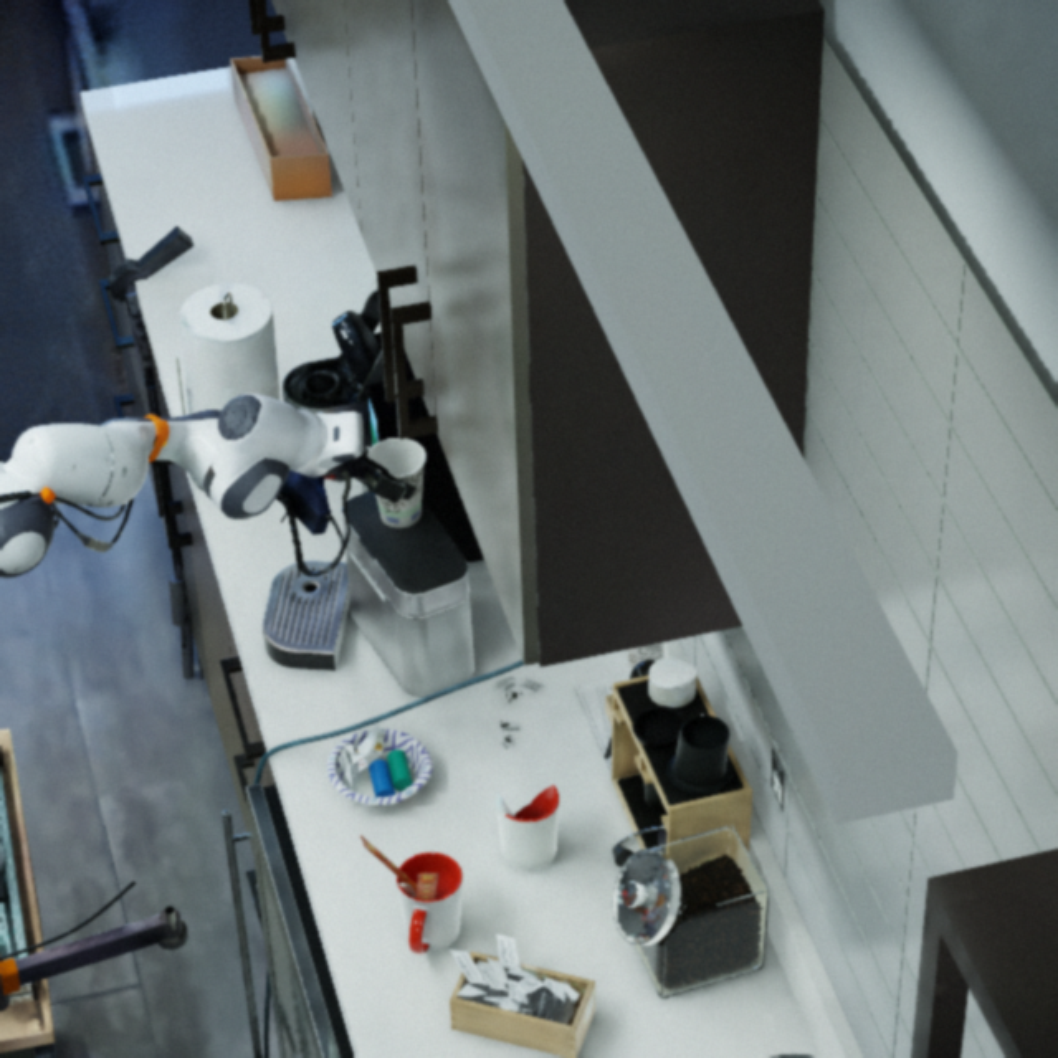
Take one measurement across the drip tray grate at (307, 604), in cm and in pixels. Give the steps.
Physical size ~ 11.9 cm
Opposite edges: (268, 597), (341, 611)
Size in pixels = sqrt((341 - 268)**2 + (611 - 597)**2) = 74 px
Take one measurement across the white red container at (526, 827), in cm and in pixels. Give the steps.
Physical size ~ 8.1 cm
Opposite edges: (499, 827), (557, 827)
Size in pixels = 557 - 499 = 58 px
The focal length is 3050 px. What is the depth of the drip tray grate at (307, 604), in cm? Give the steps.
Distance = focal length * physical size / size in pixels = 3050 * 11.9 / 74 = 490.5 cm
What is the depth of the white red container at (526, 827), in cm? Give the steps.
Distance = focal length * physical size / size in pixels = 3050 * 8.1 / 58 = 425.9 cm
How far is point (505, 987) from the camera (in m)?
4.055
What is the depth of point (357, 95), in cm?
419.8
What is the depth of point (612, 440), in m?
3.534
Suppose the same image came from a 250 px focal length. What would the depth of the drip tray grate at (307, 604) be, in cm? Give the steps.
Distance = focal length * physical size / size in pixels = 250 * 11.9 / 74 = 40.2 cm
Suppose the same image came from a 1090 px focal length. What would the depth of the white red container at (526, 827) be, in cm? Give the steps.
Distance = focal length * physical size / size in pixels = 1090 * 8.1 / 58 = 152.2 cm
